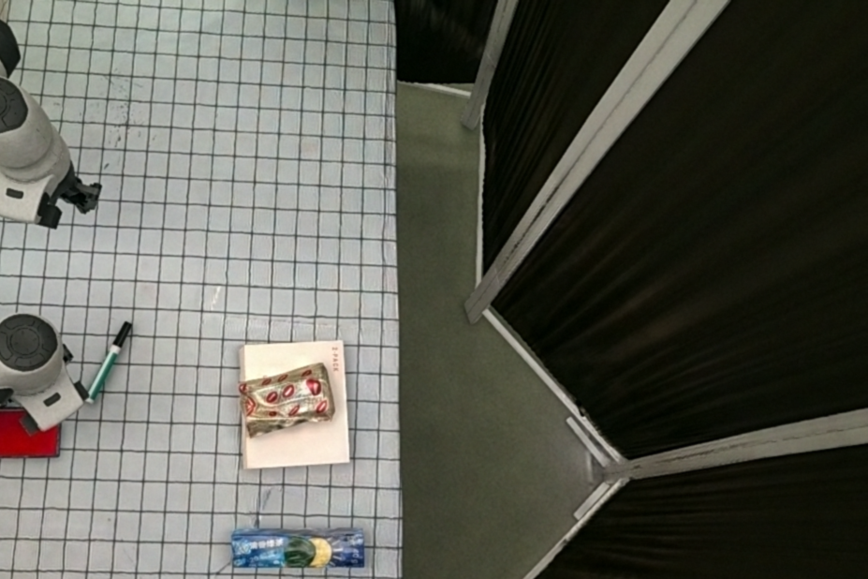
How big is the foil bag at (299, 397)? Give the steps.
Real size ≈ 14.7 cm
Edges: (241, 411), (331, 390)
Apparent size = √((331 - 241)² + (411 - 390)²) = 92 px
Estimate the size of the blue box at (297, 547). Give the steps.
Real size ≈ 20.6 cm
Edges: (232, 547), (364, 547)
Apparent size = 364 - 232 = 132 px
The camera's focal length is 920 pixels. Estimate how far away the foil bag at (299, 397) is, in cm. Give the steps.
Distance from the camera = focal length × real size / apparent size = 920 × 14.7 / 92 = 147.0 cm
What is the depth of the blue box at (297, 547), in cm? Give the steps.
Distance from the camera = focal length × real size / apparent size = 920 × 20.6 / 132 = 143.6 cm
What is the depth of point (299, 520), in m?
1.502
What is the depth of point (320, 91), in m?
1.685
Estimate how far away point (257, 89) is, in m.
1.675
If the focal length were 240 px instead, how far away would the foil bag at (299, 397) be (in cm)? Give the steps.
Distance from the camera = focal length × real size / apparent size = 240 × 14.7 / 92 = 38.3 cm
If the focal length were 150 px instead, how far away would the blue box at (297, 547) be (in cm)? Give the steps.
Distance from the camera = focal length × real size / apparent size = 150 × 20.6 / 132 = 23.4 cm
